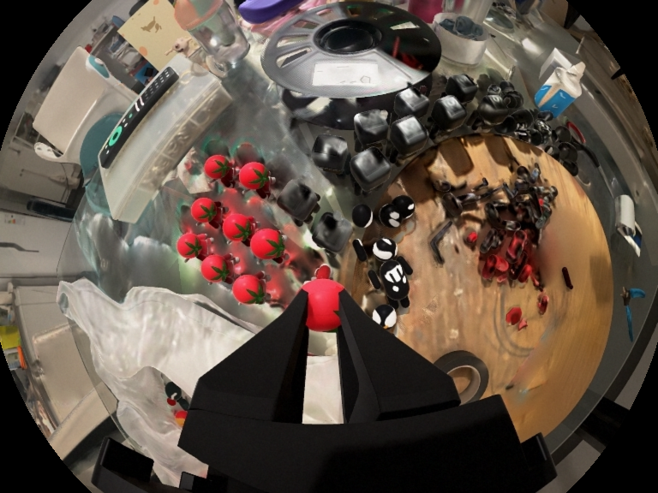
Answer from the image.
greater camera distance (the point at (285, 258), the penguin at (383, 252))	The point at (285, 258)
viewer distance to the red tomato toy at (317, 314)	9.7 centimeters
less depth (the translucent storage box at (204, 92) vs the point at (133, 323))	The point at (133, 323)
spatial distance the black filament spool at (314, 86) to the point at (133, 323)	29.2 centimeters
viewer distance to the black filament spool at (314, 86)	18.2 centimeters
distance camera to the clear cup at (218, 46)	23.0 centimeters
